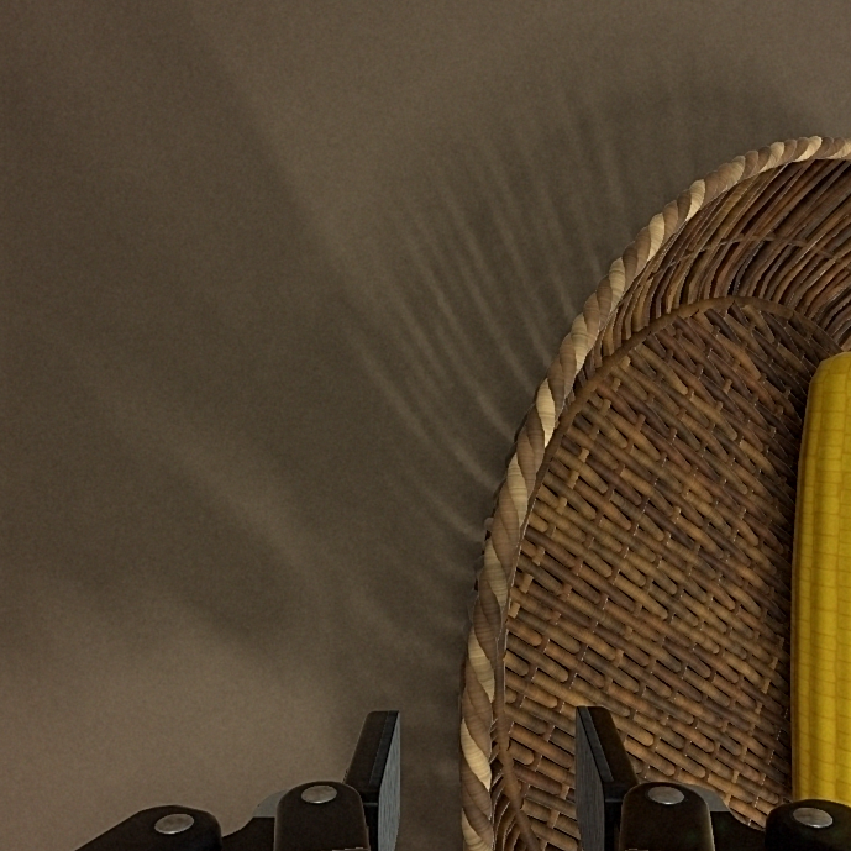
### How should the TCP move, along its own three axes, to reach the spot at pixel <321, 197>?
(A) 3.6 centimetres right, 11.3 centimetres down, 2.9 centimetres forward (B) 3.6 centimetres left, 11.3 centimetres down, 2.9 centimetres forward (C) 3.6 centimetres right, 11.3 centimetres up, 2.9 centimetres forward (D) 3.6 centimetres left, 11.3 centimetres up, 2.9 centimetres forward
(D) 3.6 centimetres left, 11.3 centimetres up, 2.9 centimetres forward

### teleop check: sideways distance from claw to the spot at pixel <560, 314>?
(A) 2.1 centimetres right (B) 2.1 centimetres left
(A) 2.1 centimetres right

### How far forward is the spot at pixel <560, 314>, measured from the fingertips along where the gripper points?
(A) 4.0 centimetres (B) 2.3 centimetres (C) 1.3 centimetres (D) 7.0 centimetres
(D) 7.0 centimetres

